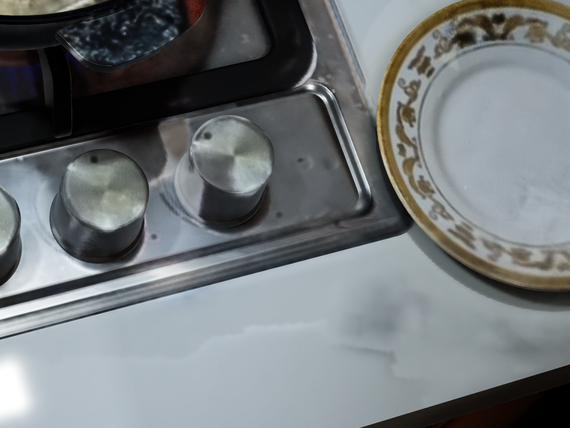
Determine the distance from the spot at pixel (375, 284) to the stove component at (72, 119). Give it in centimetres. The distance is about 15.8 cm.
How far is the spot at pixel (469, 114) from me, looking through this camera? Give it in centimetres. Close to 72.4 cm.
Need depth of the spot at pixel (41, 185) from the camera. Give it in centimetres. It's 66.5 cm away.
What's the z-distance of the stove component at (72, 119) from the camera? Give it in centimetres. Roughly 67.4 cm.
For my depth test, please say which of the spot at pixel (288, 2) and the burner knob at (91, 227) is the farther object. Probably the spot at pixel (288, 2).
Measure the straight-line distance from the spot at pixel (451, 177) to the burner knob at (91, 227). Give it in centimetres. Estimated: 18.3 cm.
